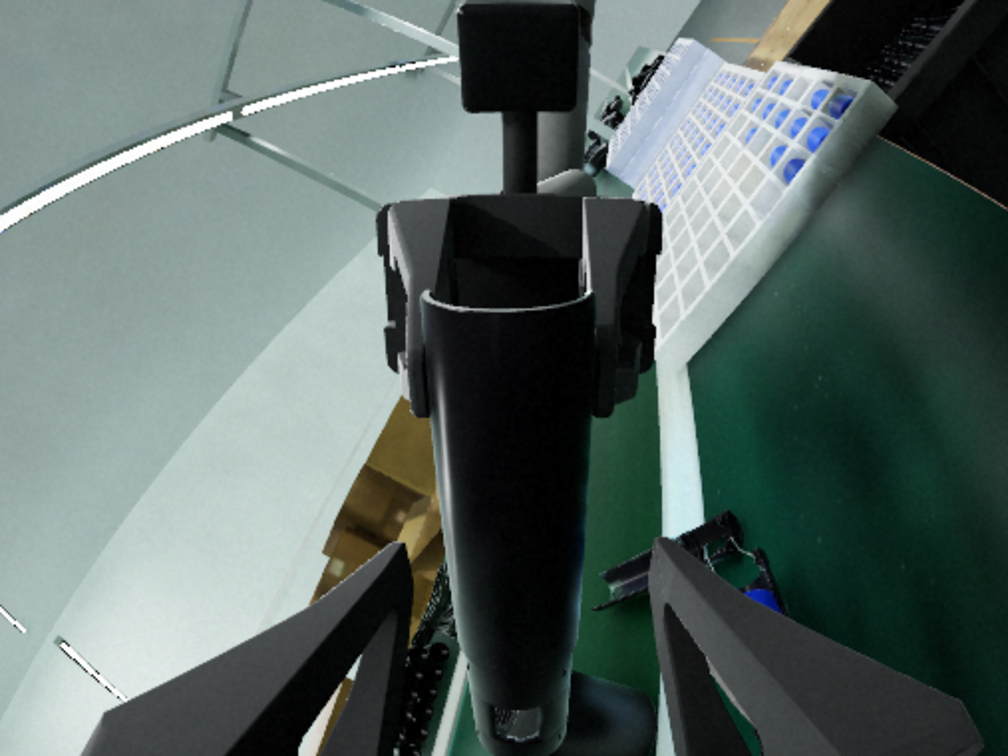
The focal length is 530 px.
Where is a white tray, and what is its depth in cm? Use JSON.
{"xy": [710, 231], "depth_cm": 56.2}
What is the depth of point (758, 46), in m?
0.936
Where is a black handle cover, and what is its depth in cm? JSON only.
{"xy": [531, 488], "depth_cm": 10.4}
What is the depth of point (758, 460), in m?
0.346
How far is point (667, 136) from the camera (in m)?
1.010
